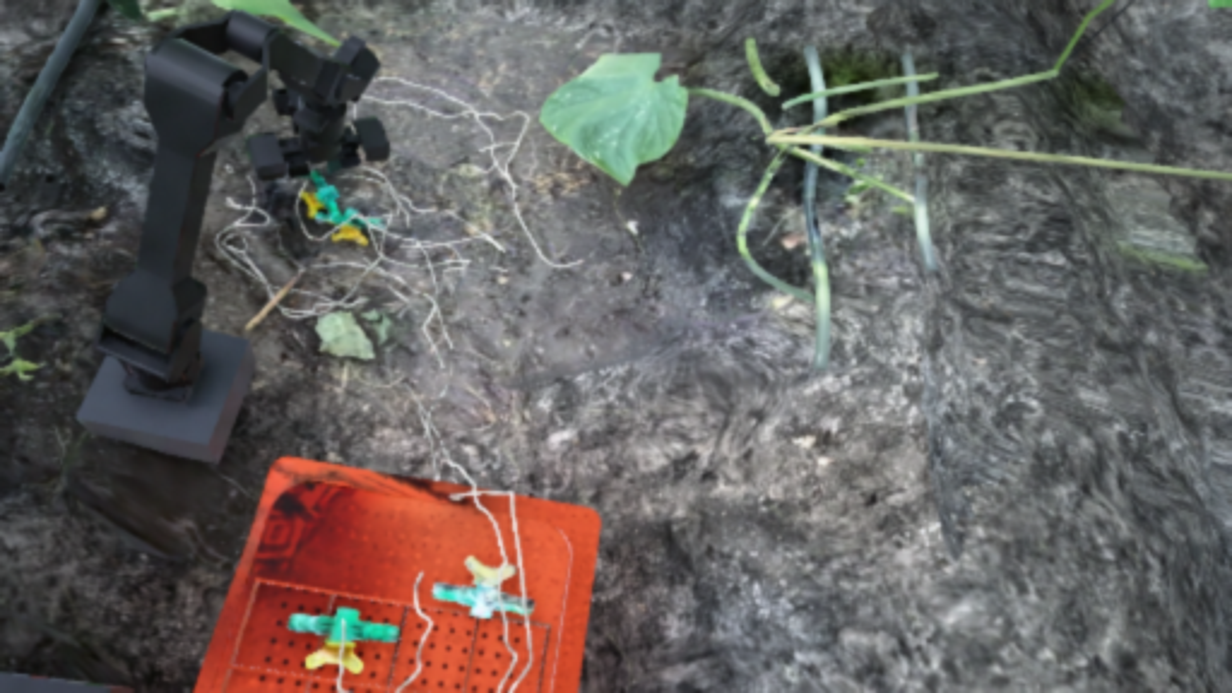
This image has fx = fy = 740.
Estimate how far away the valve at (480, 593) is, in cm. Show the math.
Actual size ≈ 4.8 cm
Opposite edges: (471, 615), (492, 568)
Size in pixels = √((492 - 471)² + (615 - 568)²) = 51 px
Depth = focal length × actual size / size in pixels = 740 × 4.8 / 51 = 69.6 cm
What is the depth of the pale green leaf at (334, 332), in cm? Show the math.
Actual size ≈ 6.7 cm
Opposite edges: (317, 330), (365, 336)
Size in pixels = √((365 - 317)² + (336 - 330)²) = 48 px
Depth = focal length × actual size / size in pixels = 740 × 6.7 / 48 = 103.3 cm
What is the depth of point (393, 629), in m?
0.696
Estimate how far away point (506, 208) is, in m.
1.206
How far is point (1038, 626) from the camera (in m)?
0.837
